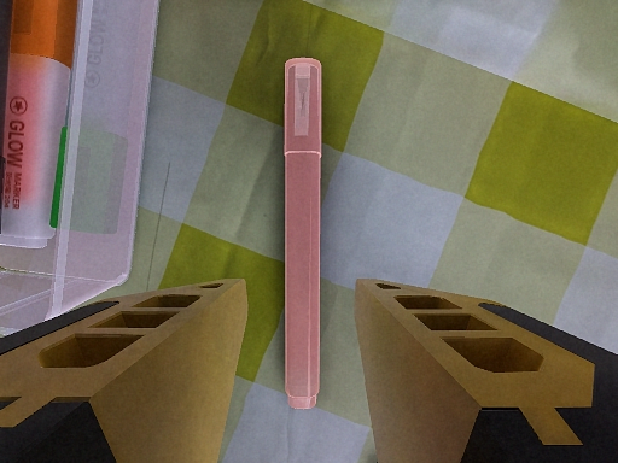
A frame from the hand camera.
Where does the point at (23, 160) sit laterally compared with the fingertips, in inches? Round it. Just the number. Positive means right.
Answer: -4
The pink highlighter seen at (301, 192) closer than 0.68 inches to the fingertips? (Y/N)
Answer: N
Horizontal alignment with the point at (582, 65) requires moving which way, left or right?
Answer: right
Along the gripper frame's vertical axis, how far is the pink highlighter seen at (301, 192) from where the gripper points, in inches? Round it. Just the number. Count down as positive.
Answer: -1
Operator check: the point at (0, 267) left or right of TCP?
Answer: left
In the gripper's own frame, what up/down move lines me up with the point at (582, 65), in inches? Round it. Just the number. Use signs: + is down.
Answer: -3
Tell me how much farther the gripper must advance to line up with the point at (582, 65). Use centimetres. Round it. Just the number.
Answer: 5
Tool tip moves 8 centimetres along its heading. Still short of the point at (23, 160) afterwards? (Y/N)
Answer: N
